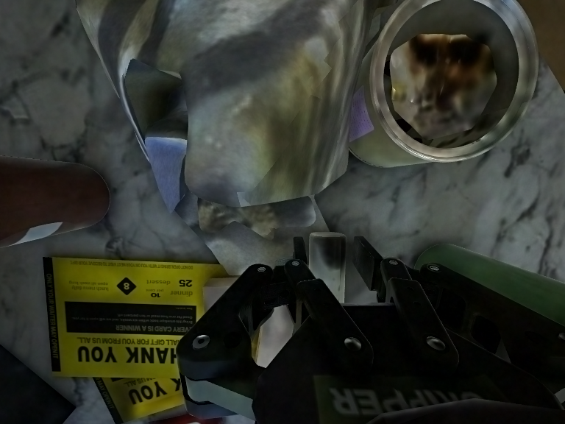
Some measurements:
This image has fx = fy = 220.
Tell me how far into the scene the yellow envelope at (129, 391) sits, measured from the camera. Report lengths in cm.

Its depth is about 19.1 cm.

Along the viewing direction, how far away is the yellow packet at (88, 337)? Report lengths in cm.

I'd estimate 18.2 cm.

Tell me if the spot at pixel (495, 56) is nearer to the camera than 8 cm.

no

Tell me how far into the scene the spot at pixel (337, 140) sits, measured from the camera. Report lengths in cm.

11.6 cm or so.

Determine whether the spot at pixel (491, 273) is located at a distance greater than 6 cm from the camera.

yes

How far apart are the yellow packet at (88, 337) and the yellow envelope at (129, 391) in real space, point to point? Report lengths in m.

Around 0.059 m, point to point.

